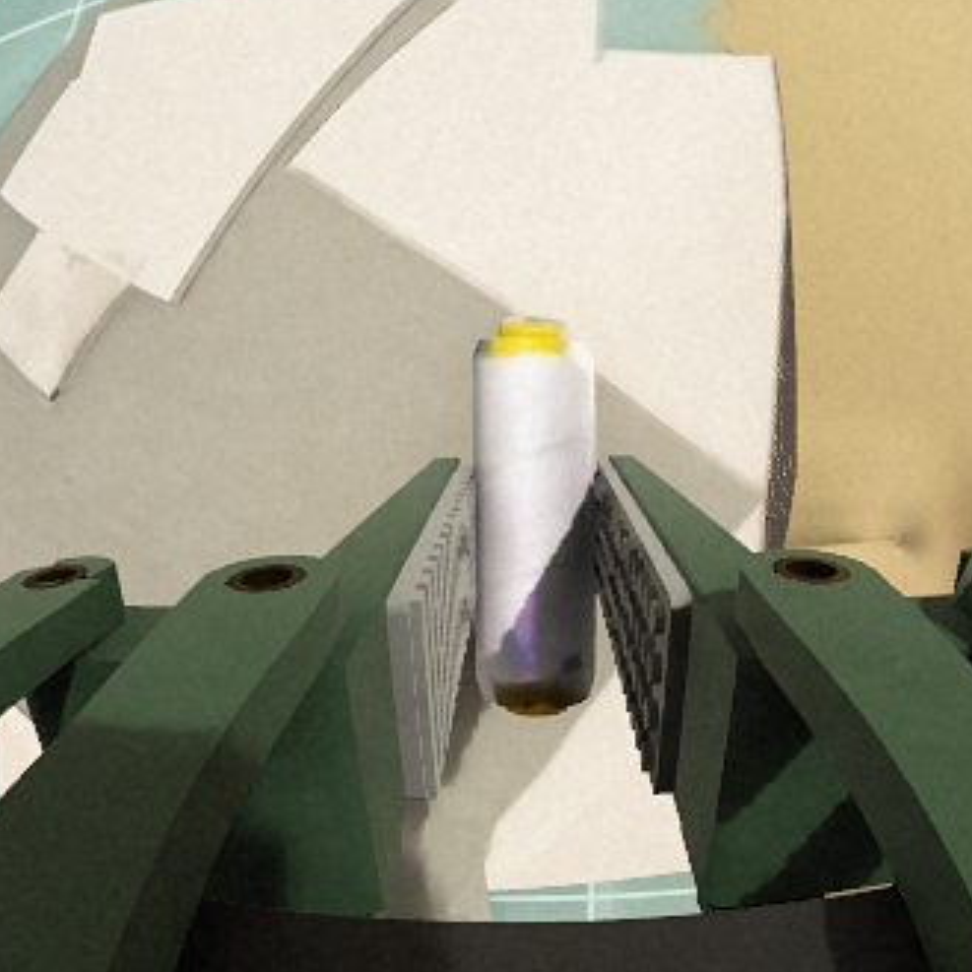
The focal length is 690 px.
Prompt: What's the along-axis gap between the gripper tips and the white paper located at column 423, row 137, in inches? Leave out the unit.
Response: 2.9

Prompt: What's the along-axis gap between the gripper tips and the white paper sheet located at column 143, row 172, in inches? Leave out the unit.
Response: 2.9

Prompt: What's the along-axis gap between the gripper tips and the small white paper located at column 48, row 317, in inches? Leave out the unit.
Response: 2.5

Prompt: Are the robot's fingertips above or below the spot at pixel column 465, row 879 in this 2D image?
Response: above

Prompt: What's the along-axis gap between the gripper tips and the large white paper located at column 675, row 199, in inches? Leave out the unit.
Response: 2.8

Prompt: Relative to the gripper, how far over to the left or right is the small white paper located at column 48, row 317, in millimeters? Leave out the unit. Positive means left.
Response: 149

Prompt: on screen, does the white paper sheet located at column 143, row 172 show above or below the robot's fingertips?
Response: above

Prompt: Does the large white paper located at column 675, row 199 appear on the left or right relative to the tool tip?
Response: right

